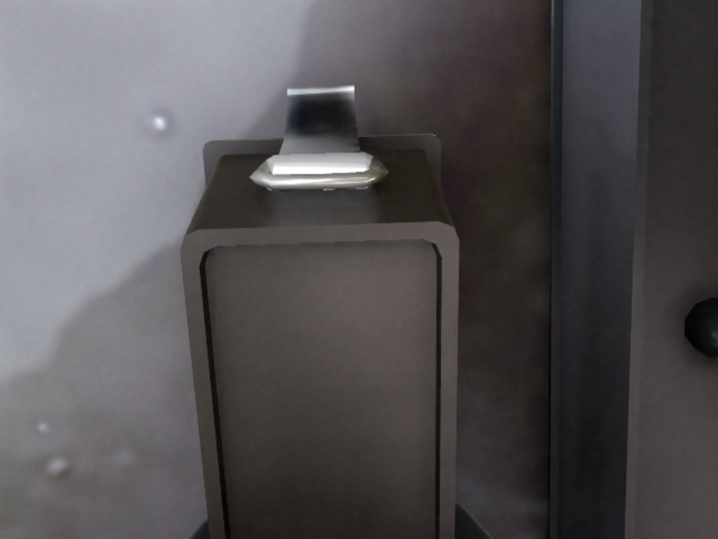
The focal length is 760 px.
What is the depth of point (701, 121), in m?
0.114
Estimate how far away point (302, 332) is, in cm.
7.9
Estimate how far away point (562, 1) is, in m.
0.139
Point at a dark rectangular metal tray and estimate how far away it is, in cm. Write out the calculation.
Position in the image: (368, 317)
Opposite edges: (186, 312), (457, 312)
Size in pixels = 457 - 186 = 271 px
Physical size: about 2.7 cm
Distance from the camera = focal length * physical size / size in pixels = 760 * 2.7 / 271 = 7.6 cm
